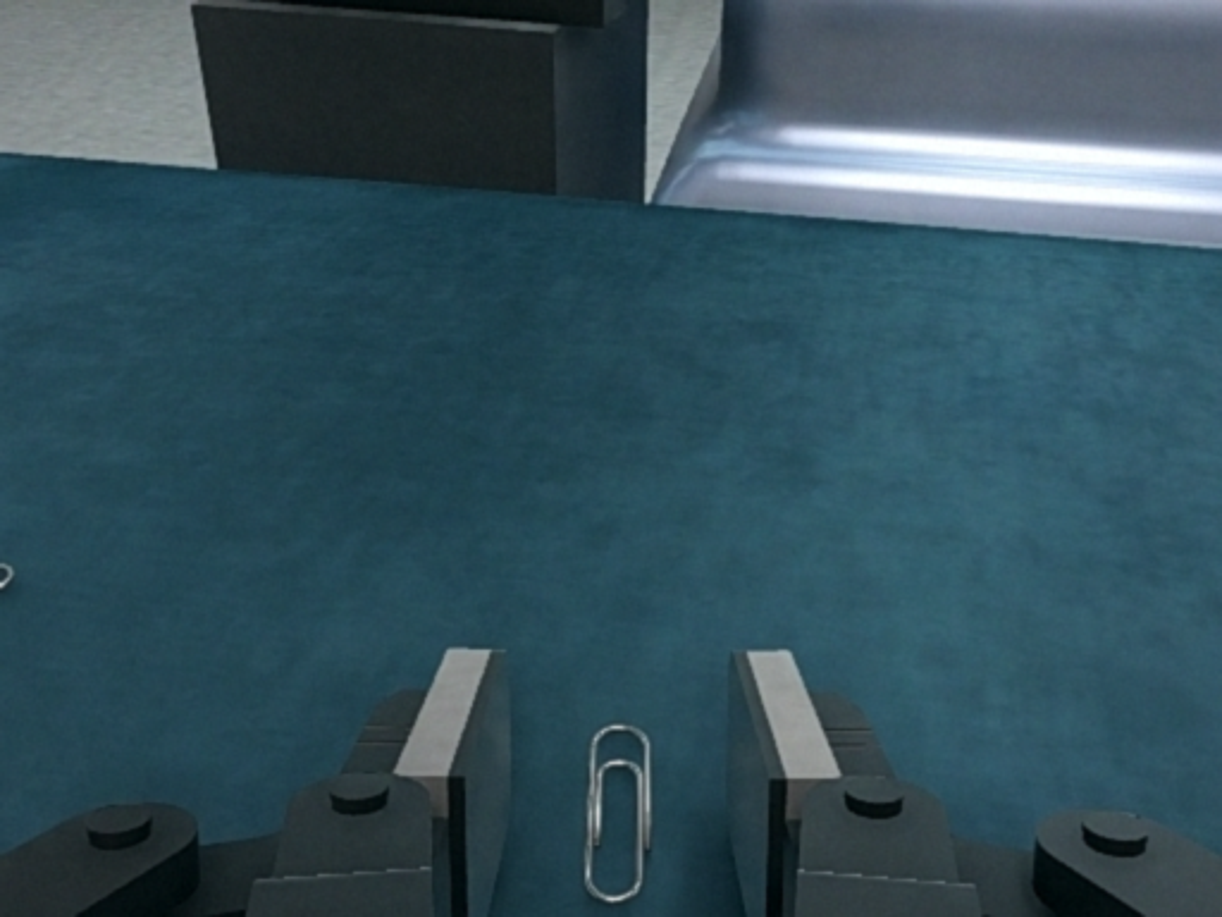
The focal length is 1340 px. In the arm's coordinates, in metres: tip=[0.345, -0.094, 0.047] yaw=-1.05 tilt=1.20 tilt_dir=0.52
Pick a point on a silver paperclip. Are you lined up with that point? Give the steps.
Silver paperclip: pixel (640, 803)
Spot straight below the gripper: (617, 843)
Offset right in the picture ≈ 0.003 m
Offset up in the picture ≈ 0.005 m
Picture right, in the arm's axes = (cos(yaw), sin(yaw)) = (cos(-1.05), sin(-1.05)) = (0.498, -0.867)
Picture up, in the arm's axes = (-sin(yaw), cos(yaw)) = (0.867, 0.498)
Move = offset right · picture right + offset up · picture up = 0.003 · (0.498, -0.867) + 0.005 · (0.867, 0.498) = (0.006, 0.000) m
Goal = tip + move = (0.345, -0.094) + (0.006, 0.000) = (0.351, -0.094) m
Length of the move = √(0.006² + 0.000²) = 0.006 m
Lined up (within 0.02 m)? 0.006 < 0.02, so yes
